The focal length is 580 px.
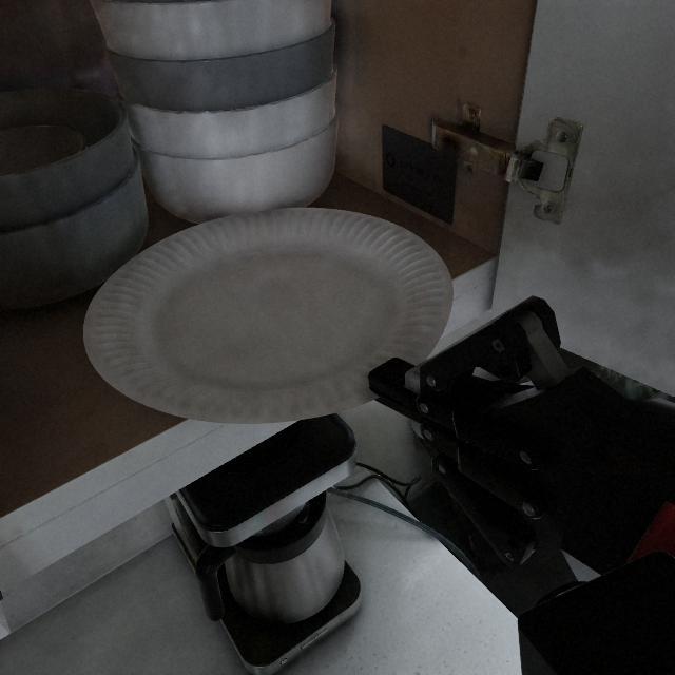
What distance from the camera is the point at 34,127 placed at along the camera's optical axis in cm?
44.0

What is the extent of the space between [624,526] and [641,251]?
0.734 feet

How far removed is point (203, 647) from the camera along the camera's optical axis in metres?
0.75

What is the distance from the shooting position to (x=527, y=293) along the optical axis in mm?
419

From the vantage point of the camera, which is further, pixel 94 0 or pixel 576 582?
pixel 94 0

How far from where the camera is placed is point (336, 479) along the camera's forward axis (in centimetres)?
56.9

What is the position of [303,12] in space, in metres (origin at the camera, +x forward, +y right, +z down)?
(0.386, -0.023, -0.216)

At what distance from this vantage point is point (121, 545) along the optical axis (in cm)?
82.6

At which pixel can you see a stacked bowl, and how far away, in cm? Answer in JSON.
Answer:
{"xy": [294, 113], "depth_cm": 41.7}

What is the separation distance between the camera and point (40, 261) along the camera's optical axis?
14.49 inches

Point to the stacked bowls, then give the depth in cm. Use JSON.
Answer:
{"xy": [259, 175], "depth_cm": 43.1}

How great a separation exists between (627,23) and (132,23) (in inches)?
11.44

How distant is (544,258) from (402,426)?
84.0 cm

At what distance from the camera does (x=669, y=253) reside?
1.105ft

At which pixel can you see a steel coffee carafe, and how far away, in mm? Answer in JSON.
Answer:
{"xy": [285, 597], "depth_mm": 686}

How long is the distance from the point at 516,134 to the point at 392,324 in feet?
0.49

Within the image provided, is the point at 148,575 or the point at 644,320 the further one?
the point at 148,575

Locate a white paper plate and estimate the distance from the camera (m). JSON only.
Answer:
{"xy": [259, 299], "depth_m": 0.383}

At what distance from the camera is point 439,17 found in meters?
0.38

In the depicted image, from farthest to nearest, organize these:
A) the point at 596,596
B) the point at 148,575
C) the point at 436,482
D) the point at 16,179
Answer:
the point at 436,482
the point at 148,575
the point at 16,179
the point at 596,596

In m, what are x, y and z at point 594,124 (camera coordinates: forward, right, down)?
(0.329, 0.145, -0.120)
